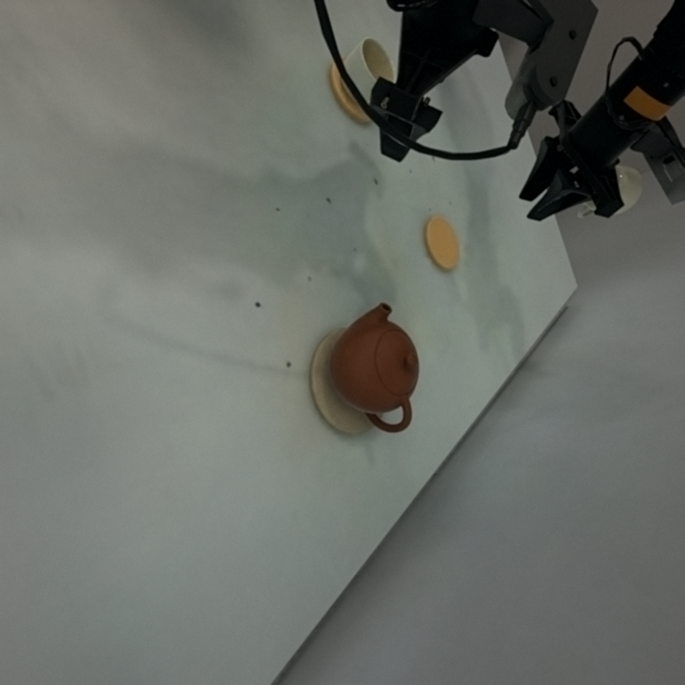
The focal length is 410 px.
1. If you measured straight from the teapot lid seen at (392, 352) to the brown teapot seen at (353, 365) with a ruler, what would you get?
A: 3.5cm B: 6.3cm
A
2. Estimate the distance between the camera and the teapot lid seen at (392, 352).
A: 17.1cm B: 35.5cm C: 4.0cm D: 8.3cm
B
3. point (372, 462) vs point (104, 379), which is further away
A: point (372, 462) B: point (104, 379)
A
